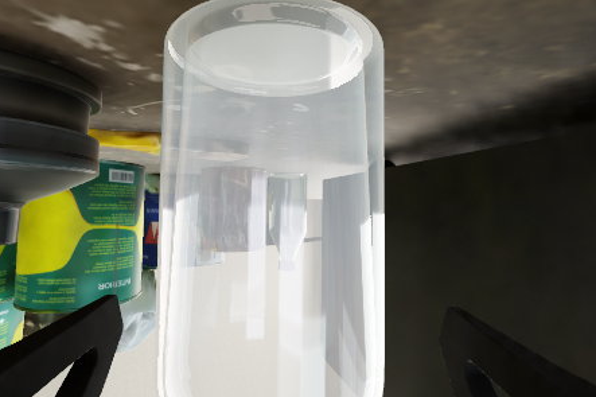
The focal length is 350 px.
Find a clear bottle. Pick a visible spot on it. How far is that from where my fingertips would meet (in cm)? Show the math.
Where the fingertips would meet: at (280, 316), depth ≈ 10.7 cm
Clear bottle: at (254, 361), depth ≈ 7.6 cm
Ahead = object depth - fingertip depth = 7.6 - 10.7 = -3.1 cm
Right of the fingertips ≈ -0.6 cm
Down from the fingertips ≈ -0.2 cm
Straight-line distance = √(ahead² + right² + down²) = √((-3.1)² + (-0.6)² + (-0.2)²) = 3.2 cm
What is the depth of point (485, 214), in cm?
18.8
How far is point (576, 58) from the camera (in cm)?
13.9
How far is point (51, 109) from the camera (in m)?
0.14
